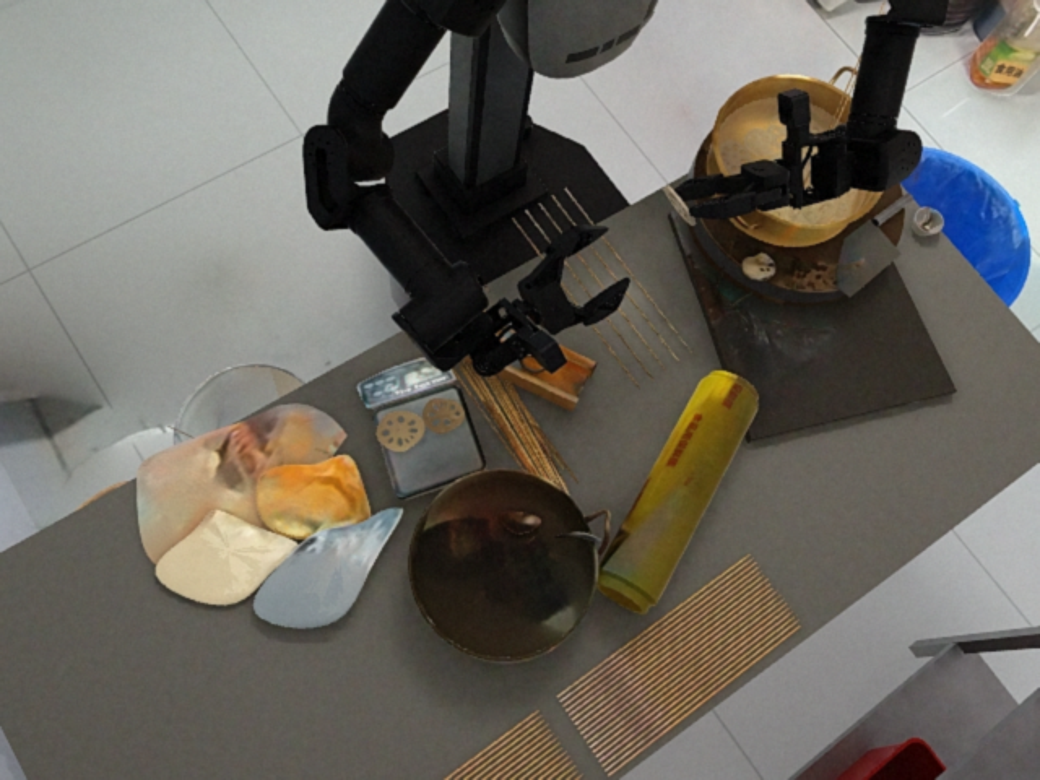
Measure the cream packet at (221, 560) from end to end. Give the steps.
Actual size ≈ 14.6 cm
Edge pixels: (185, 597), (255, 526)
Size in pixels = √((255 - 185)² + (597 - 526)²) = 100 px
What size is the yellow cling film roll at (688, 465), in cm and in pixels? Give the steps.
Actual size ≈ 41.9 cm
Edge pixels: (617, 604), (736, 375)
Size in pixels = √((736 - 617)² + (604 - 375)²) = 258 px
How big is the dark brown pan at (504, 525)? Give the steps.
Actual size ≈ 29.3 cm
Edge pixels: (460, 651), (546, 479)
Size in pixels = √((546 - 460)² + (651 - 479)²) = 192 px
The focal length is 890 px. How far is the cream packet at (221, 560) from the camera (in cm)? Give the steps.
Depth = focal length · actual size / size in pixels = 890 · 14.6 / 100 = 129.9 cm
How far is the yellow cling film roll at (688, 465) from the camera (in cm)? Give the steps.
Depth = focal length · actual size / size in pixels = 890 · 41.9 / 258 = 144.5 cm
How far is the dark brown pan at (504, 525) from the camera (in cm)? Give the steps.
Depth = focal length · actual size / size in pixels = 890 · 29.3 / 192 = 135.8 cm
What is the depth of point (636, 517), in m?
1.396
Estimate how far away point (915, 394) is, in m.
1.585
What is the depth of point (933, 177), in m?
2.164
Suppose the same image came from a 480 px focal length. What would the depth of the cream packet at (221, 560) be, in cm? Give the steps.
Depth = focal length · actual size / size in pixels = 480 · 14.6 / 100 = 70.1 cm
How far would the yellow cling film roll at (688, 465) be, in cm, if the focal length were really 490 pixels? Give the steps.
Depth = focal length · actual size / size in pixels = 490 · 41.9 / 258 = 79.6 cm
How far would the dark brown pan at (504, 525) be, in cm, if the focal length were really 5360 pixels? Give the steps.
Depth = focal length · actual size / size in pixels = 5360 · 29.3 / 192 = 818.0 cm
